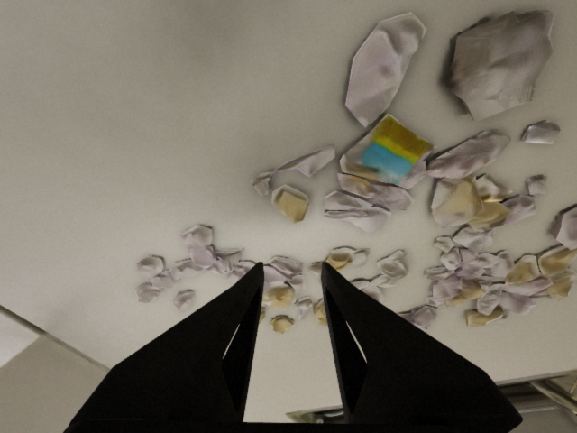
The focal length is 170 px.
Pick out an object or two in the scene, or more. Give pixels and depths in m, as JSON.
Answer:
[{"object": "pale grey fragment", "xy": [481, 306], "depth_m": 0.186}, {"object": "yellow scrap", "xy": [287, 200], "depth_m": 0.140}]

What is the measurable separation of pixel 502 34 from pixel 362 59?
0.069 meters

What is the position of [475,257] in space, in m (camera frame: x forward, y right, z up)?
(0.158, 0.174, -0.038)

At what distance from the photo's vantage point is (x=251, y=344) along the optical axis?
8.1 centimetres

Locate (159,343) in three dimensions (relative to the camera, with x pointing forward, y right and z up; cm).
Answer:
(4.4, -3.4, -3.3)

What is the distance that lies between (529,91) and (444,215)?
83mm

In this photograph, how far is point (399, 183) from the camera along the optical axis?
0.430 ft

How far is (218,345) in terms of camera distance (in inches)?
1.88

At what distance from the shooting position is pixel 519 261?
0.165 m

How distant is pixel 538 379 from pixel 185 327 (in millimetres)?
517

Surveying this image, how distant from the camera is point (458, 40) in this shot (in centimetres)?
9.6

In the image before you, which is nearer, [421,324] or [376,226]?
[376,226]

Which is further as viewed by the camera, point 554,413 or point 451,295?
point 554,413

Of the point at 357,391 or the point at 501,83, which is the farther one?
the point at 501,83

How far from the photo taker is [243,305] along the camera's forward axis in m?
0.069

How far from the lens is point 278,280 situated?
0.575 feet

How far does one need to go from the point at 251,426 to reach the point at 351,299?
0.046 metres

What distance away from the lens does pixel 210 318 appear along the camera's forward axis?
0.174 feet
